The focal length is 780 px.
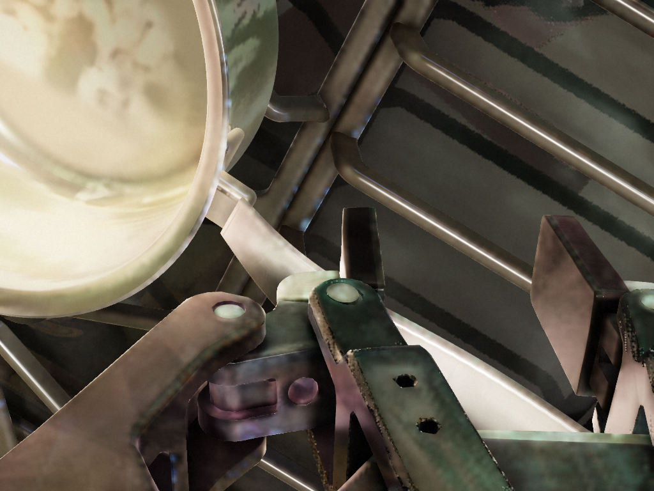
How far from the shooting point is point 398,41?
30.9cm

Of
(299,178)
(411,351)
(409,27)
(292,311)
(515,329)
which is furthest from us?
(515,329)

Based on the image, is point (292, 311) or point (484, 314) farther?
point (484, 314)

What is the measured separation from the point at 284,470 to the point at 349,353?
12.58 inches

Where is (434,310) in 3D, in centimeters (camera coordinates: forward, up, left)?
(42.3, -3.5, -5.9)

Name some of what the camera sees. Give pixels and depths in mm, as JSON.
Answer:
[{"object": "stove grate", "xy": [379, 77], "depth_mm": 335}]

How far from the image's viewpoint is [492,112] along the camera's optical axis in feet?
0.981

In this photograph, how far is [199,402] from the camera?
12.5cm

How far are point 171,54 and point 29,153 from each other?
0.287 feet

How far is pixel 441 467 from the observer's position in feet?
0.274

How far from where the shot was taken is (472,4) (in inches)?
13.88

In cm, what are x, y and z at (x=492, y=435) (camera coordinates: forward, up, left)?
(10.0, -2.4, -2.1)

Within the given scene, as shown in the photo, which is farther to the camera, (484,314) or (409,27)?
(484,314)

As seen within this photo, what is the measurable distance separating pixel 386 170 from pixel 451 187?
3.4cm

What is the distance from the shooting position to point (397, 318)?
240 millimetres

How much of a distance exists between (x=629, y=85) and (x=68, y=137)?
0.254 meters

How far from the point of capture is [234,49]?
0.820 feet

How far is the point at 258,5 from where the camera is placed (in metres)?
0.271
